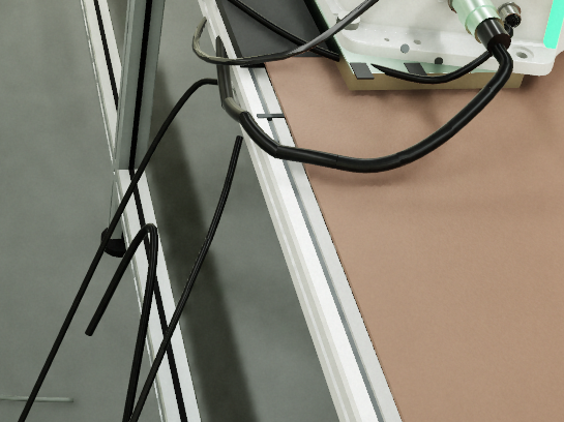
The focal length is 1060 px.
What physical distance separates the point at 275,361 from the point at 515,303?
0.942 metres

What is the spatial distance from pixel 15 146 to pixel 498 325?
1312 millimetres

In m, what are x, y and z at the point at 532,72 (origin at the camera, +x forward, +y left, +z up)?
(0.734, -0.177, 0.097)

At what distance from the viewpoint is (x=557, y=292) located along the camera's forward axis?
23.52 inches

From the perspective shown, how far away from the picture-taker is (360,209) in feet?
2.041

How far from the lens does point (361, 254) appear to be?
0.593 m

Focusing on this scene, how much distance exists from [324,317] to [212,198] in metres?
1.176

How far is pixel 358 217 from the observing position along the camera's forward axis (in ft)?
2.022

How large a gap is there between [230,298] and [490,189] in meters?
0.954

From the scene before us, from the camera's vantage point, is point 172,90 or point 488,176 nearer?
point 488,176

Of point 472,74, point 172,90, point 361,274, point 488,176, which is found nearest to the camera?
point 361,274

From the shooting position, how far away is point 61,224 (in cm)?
163.3

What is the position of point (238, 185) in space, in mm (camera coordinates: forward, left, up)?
(1769, 72, 42)

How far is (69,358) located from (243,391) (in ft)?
0.776

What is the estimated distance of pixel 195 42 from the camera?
0.760 m

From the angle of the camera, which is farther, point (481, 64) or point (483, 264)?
point (481, 64)

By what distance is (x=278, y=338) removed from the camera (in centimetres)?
153.5

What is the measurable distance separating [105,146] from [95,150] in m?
0.019

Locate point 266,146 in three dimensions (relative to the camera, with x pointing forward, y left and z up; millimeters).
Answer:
(640, 9, 39)

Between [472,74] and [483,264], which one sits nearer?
[483,264]

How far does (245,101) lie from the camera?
2.306ft

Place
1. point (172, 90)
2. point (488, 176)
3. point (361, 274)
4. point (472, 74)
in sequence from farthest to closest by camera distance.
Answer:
point (172, 90)
point (472, 74)
point (488, 176)
point (361, 274)

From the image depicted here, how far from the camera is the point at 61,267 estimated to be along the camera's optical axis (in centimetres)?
156.9
